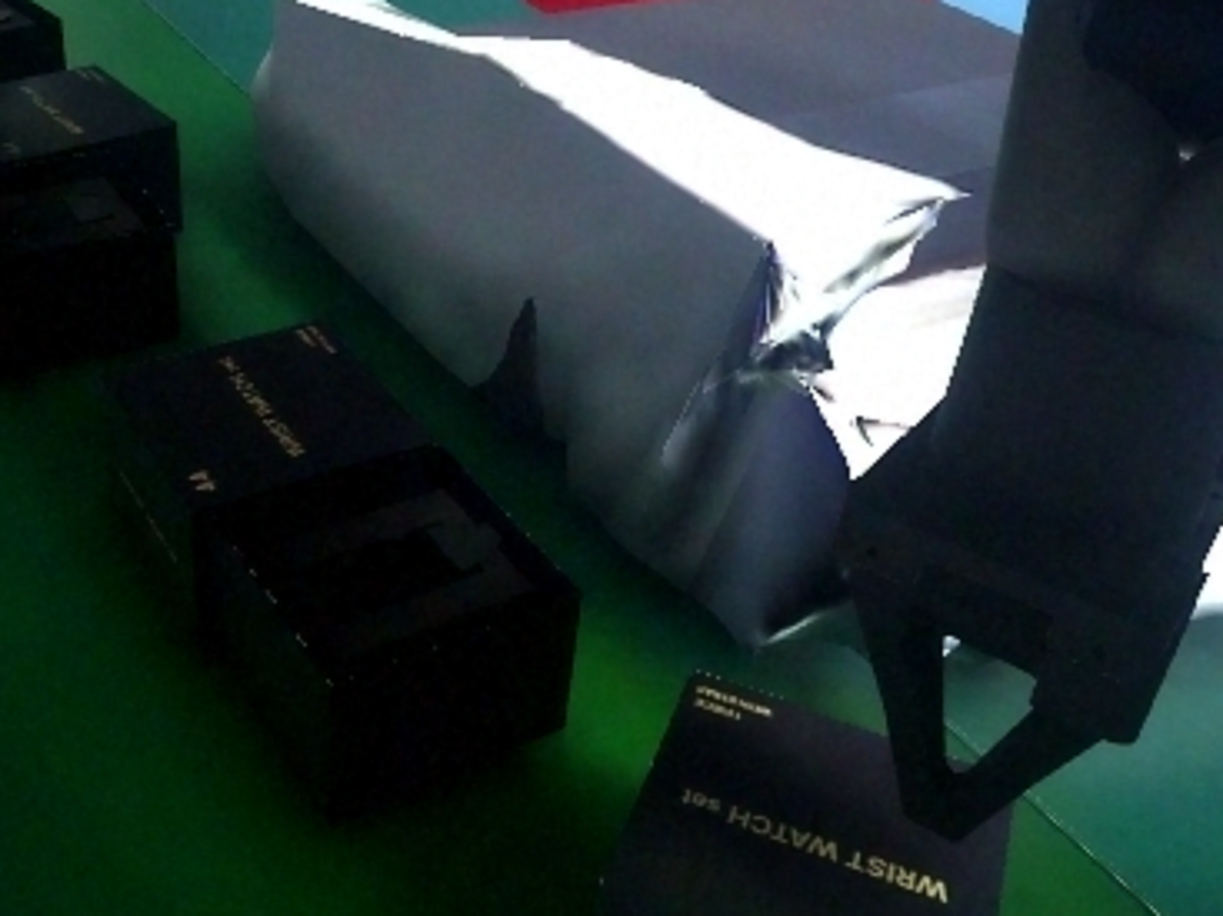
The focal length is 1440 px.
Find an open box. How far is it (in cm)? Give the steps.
Position in the image: (444, 694)
Edge pixels: (240, 685), (545, 554)
Apparent span = sqrt((545 - 240)^2 + (685 - 554)^2) = 332 px
Physical span ≈ 11.7 cm
Distance = focal length * physical span / apparent span = 1440 * 11.7 / 332 = 50.7 cm
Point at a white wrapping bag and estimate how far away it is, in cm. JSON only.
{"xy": [521, 148], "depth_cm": 59.3}
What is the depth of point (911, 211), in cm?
50.1
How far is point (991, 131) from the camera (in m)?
0.750
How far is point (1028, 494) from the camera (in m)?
0.294
